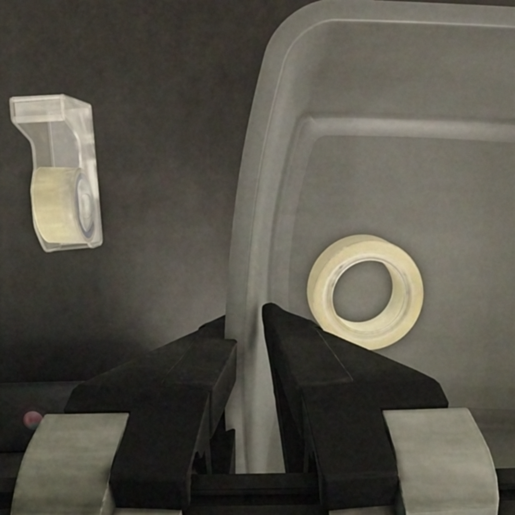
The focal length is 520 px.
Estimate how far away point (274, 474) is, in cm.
8.9
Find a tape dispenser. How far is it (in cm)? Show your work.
Location: (50, 140)
Edges: (49, 94), (62, 250)
Size in the image = sqrt((62 - 49)^2 + (250 - 94)^2) = 157 px
Physical size: about 8.4 cm
Distance = focal length * physical size / size in the image = 520 * 8.4 / 157 = 27.8 cm
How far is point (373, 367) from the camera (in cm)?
10.2
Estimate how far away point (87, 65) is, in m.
0.280
